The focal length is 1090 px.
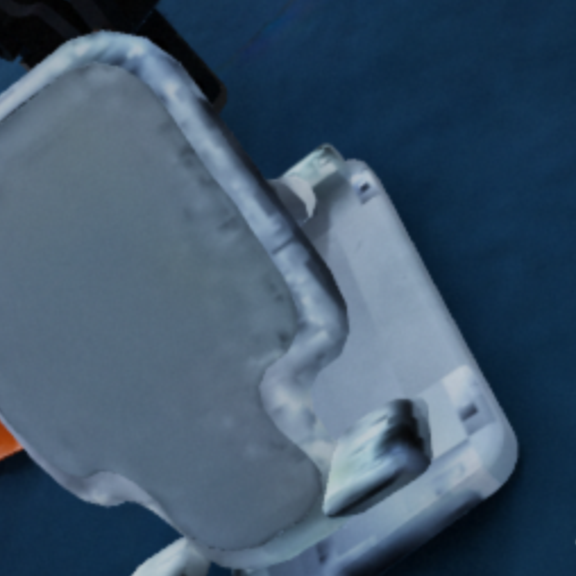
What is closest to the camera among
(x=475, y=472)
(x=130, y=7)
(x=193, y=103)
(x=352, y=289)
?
(x=193, y=103)

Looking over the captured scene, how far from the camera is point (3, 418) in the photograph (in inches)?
7.53

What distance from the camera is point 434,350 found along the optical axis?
221 millimetres

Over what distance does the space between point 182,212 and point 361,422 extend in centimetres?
4.7

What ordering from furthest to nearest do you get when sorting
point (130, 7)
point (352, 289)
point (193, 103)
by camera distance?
point (130, 7), point (352, 289), point (193, 103)

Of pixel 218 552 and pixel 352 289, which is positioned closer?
pixel 218 552

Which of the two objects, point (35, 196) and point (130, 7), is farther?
point (130, 7)

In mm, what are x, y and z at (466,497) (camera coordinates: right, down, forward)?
(32, 38, 200)

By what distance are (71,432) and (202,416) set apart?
2.4 cm

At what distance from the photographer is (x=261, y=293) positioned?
0.582 feet

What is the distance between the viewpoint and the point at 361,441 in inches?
7.08

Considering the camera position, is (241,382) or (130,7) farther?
(130,7)

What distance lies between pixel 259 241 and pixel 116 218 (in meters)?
0.024

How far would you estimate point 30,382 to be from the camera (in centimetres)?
18.6

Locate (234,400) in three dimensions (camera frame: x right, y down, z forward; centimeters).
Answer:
(-0.9, 1.9, 18.1)

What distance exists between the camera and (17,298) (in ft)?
0.601

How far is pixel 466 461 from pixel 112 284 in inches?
2.85

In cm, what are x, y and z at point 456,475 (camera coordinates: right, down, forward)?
(3.1, 3.4, 19.9)

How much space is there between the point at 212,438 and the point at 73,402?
25 mm

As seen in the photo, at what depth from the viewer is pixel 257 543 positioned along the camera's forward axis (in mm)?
188

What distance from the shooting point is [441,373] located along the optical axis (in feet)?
0.709

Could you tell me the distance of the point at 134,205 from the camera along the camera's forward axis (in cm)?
17.7
